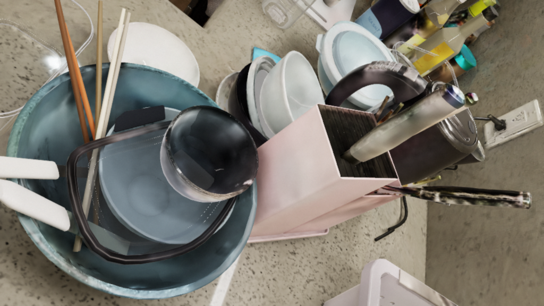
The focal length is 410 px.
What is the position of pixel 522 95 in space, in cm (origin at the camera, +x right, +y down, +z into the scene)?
(53.1, -12.1, 87.4)

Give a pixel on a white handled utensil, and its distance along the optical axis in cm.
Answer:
(11, 197), 31.6 cm

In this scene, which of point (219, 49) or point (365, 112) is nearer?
point (365, 112)

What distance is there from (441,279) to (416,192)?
31.6cm

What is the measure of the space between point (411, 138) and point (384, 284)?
0.213 meters

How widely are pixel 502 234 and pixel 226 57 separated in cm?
57.6

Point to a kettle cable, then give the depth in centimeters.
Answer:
(391, 229), 77.9 centimeters

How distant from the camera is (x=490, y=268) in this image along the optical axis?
70.2cm

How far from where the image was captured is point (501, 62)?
3.258 feet

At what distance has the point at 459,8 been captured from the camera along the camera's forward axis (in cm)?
131.2

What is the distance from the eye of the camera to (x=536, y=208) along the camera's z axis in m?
0.698

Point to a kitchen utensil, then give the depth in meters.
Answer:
(435, 105), 0.344 meters

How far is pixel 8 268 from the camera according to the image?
0.411 metres

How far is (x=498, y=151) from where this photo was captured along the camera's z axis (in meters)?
0.839

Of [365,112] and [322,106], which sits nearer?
[322,106]

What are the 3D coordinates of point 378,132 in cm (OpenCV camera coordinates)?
(9.8, -1.9, 38.1)

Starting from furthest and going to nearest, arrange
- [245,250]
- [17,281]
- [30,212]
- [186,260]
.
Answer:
[245,250], [186,260], [17,281], [30,212]

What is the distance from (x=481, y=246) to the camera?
2.430 ft

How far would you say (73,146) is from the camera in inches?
18.89

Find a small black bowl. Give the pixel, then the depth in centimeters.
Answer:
(236, 171), 49.0 centimeters

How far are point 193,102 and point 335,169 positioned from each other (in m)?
0.210
